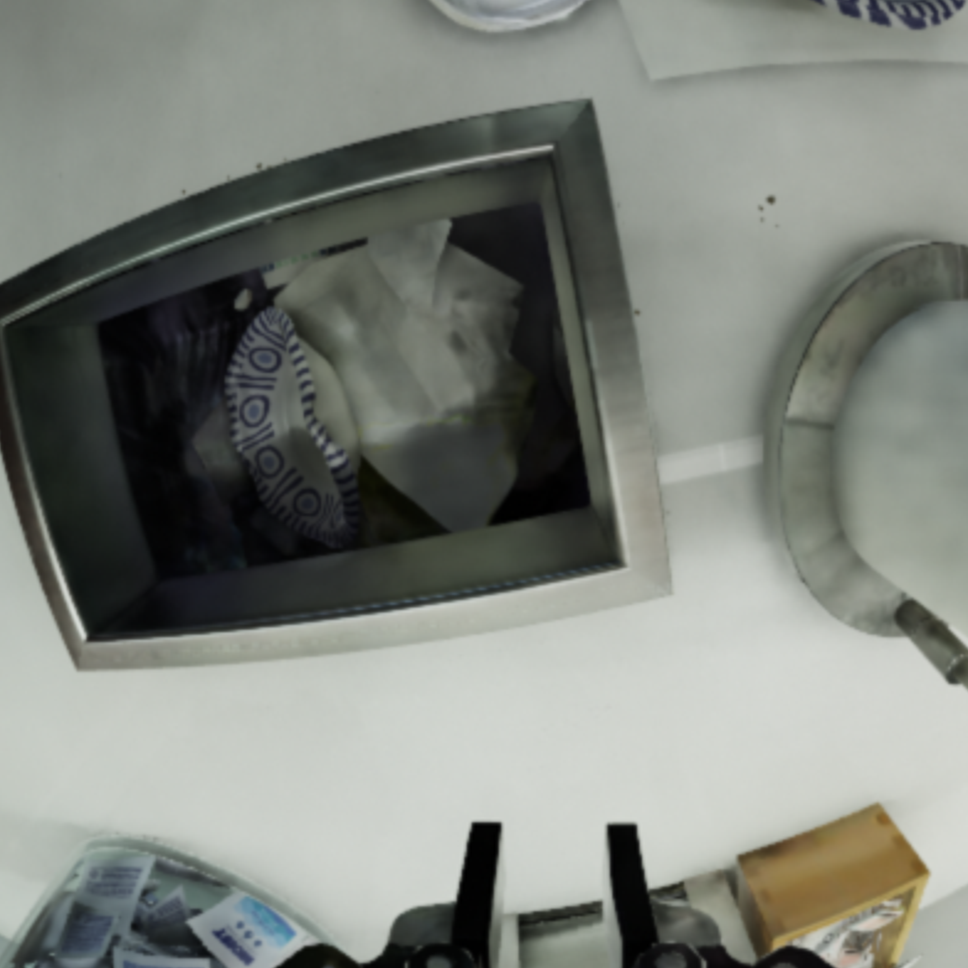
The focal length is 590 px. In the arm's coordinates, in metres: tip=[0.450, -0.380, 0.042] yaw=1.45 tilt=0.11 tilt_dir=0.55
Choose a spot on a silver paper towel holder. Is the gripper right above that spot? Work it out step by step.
Silver paper towel holder: at (850, 327)
Going straight down, the gripper lands at: (534, 637)
Offset right in the picture: about 0.112 m
Offset up in the picture: about 0.121 m
Picture right, in the arm's axes = (cos(yaw), sin(yaw)) = (cos(1.45), sin(1.45)) = (0.121, 0.993)
Picture up, in the arm's axes = (-sin(yaw), cos(yaw)) = (-0.993, 0.121)
Move = offset right * picture right + offset up * picture up = 0.112 * (0.121, 0.993) + 0.121 * (-0.993, 0.121) = (-0.107, 0.126) m
Goal = tip + move = (0.450, -0.380) + (-0.107, 0.126) = (0.343, -0.254) m
Length of the move = sqrt((-0.107)^2 + 0.126^2) = 0.165 m
Lined up (within 0.02 m)? 0.165 >= 0.02, so no
